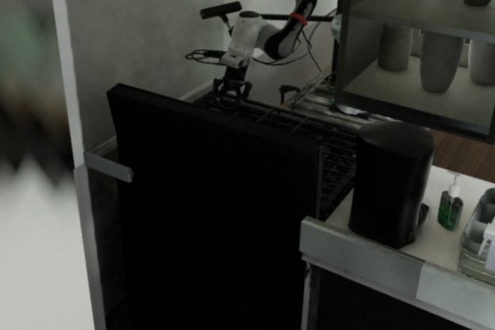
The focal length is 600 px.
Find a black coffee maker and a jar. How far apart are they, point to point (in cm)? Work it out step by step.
Black coffee maker: pixel (379, 186), depth ≈ 163.4 cm
Jar: pixel (394, 56), depth ≈ 151.9 cm
Gap across the image ≈ 34.2 cm
Depth gap = 163.4 - 151.9 = 11.5 cm
Total distance = √(gap across the image² + depth gap²) = √(34.2² + 11.5²) = 36.1 cm
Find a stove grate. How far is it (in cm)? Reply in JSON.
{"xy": [345, 176], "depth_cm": 197.8}
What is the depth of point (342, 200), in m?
1.908
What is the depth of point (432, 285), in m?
1.492
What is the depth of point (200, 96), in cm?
263.8
